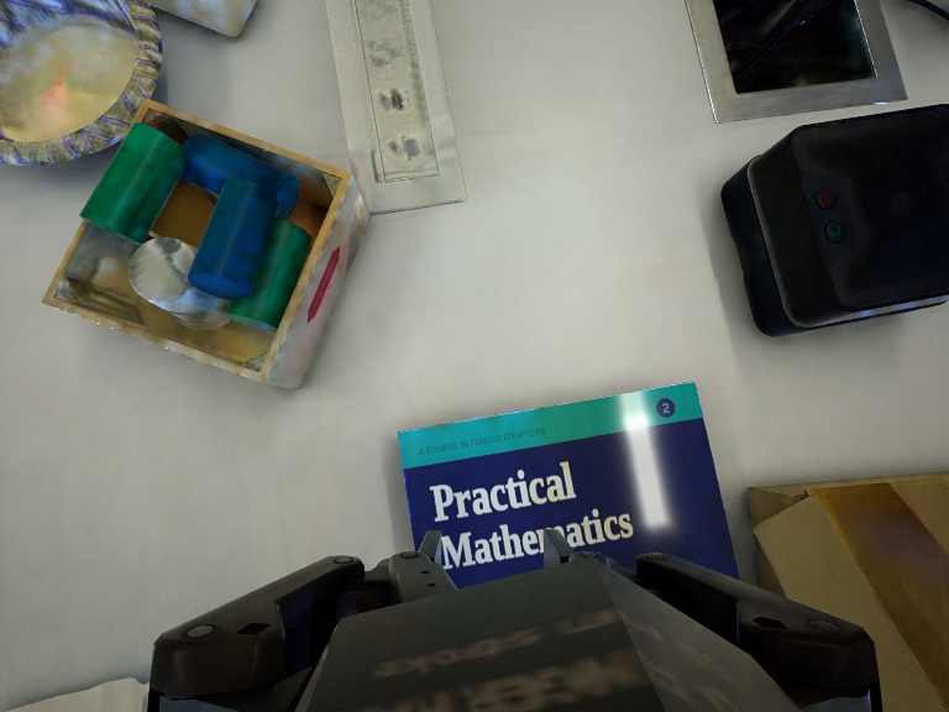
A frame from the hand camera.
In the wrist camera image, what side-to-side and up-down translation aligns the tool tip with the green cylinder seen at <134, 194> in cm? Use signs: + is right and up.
-19.1, 17.5

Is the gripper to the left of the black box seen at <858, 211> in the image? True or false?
True.

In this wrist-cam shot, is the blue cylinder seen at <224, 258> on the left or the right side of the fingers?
left

